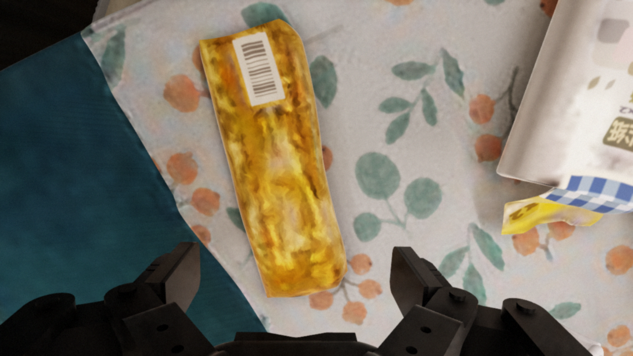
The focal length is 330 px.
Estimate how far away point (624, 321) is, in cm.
28.3
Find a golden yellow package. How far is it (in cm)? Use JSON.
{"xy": [280, 139], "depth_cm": 21.1}
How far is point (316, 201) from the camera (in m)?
0.22
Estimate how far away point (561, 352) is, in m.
0.08
